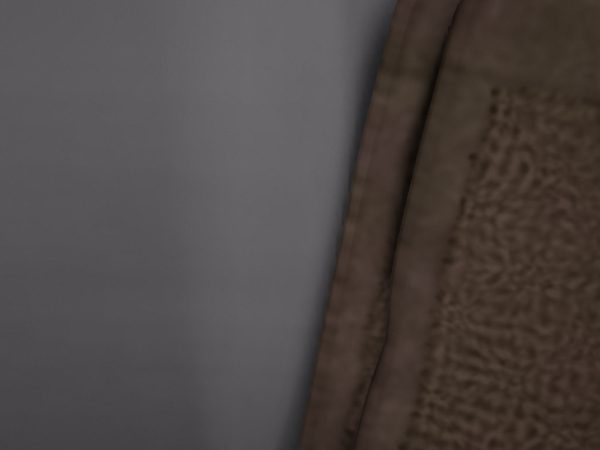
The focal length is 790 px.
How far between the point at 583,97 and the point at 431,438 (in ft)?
0.185

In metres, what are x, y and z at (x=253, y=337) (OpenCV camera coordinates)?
(-0.008, 0.019, 0.132)

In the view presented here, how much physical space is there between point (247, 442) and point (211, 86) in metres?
0.061

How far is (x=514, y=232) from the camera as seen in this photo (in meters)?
0.116

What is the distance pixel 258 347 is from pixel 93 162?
0.041 meters

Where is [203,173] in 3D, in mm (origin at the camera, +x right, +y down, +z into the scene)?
(-15, -8, 126)

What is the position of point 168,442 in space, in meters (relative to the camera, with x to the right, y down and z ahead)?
(-0.023, 0.038, 0.137)

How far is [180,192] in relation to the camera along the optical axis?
127mm

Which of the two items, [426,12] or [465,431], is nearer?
[426,12]

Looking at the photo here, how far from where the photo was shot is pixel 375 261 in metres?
0.123

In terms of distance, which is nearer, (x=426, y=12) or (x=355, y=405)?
(x=426, y=12)

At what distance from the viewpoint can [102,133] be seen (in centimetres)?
12.5

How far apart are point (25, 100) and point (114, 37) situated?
1.8cm

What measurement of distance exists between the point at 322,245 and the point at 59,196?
44 millimetres

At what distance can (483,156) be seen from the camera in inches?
4.41

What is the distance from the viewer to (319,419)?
0.424ft

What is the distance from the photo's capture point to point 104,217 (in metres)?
0.128

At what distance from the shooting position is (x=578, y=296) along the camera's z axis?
118mm

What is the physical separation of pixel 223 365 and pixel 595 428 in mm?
59

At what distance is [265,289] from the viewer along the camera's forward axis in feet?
0.425
